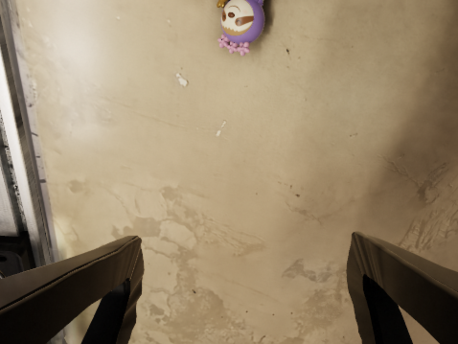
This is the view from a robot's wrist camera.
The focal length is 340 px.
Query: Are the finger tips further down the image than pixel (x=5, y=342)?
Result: No.
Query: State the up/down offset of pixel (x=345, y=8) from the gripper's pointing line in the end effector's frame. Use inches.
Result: It's 3 inches up.
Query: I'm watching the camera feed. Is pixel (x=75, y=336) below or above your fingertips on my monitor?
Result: Pixel (x=75, y=336) appears below the fingertips in the shot.
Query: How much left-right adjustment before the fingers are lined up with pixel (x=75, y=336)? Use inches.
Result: Maybe 8 inches to the left.
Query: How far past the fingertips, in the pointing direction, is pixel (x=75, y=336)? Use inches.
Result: Roughly 9 inches.
